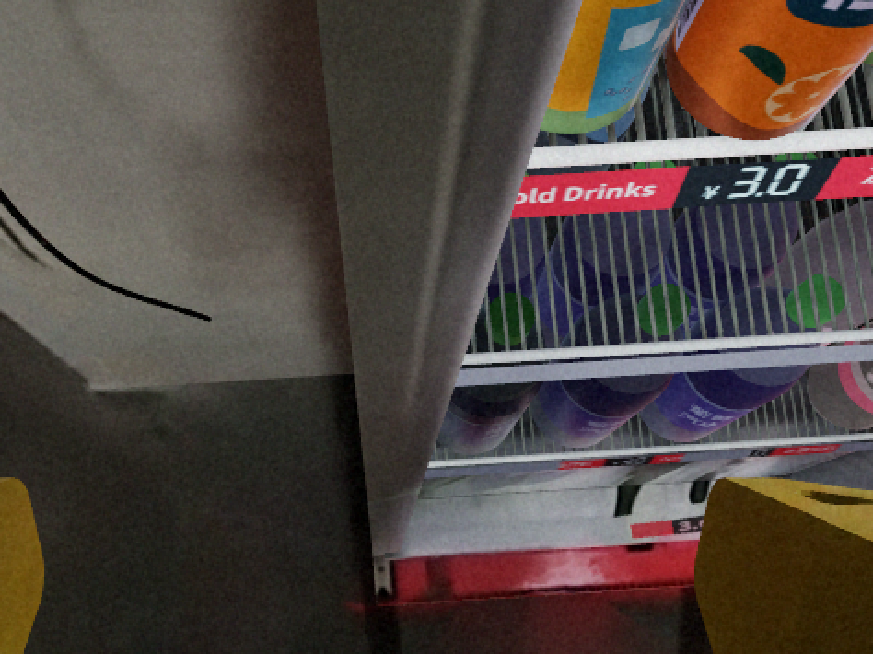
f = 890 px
Q1. What horizontal-and-vertical displacement aligns the gripper with pixel (549, 111)? In centimeters, please.
A1. right: 6, up: 1

Q2. Distance from the jaw tips to pixel (549, 111) along the approach axis? In centimeters, please. Number only.
A2. 22

